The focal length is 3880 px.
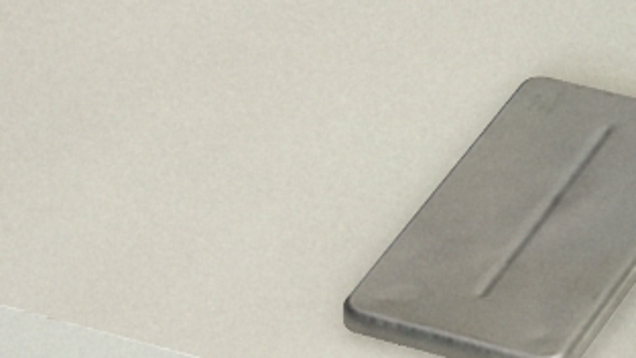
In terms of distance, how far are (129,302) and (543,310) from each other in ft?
0.585

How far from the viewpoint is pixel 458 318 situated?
161.9 cm

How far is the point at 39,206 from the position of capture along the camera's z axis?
1718 millimetres

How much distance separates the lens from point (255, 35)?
183.0cm

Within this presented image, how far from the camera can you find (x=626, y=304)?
64.69 inches

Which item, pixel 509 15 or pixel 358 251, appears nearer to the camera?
pixel 358 251

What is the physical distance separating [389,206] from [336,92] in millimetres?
96

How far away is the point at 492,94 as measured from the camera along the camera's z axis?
5.843ft

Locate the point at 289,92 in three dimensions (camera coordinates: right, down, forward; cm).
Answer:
(-1.3, -4.0, 178.8)

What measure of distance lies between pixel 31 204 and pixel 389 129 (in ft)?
0.550

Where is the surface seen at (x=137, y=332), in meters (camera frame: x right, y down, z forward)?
(-0.076, 0.065, 1.638)

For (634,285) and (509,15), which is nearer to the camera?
(634,285)

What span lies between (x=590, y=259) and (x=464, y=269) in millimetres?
54

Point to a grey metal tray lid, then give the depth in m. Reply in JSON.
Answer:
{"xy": [537, 304], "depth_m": 1.626}

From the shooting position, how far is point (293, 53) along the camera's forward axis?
1.815m

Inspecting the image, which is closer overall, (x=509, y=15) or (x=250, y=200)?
(x=250, y=200)

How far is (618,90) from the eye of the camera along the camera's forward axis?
1780mm

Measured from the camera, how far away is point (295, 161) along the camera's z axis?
174.1 centimetres
